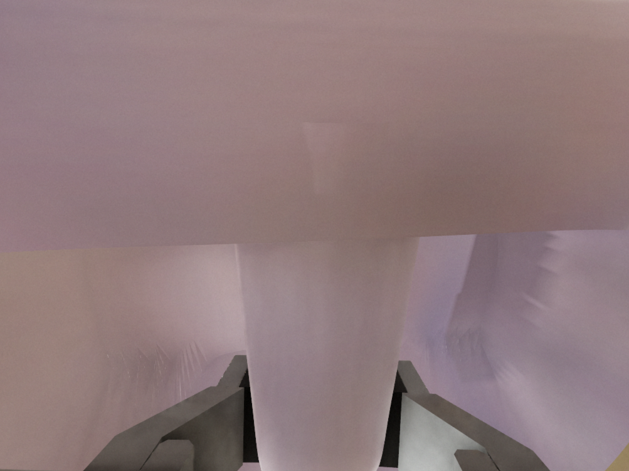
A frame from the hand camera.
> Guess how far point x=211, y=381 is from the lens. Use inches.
3.8 inches
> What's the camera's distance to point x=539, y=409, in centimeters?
9.1 centimeters
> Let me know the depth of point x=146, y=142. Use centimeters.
3.0 centimeters
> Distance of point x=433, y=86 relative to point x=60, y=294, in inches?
3.7 inches
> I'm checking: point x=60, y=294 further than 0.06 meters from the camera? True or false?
true
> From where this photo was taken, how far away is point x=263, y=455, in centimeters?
6.2 centimeters
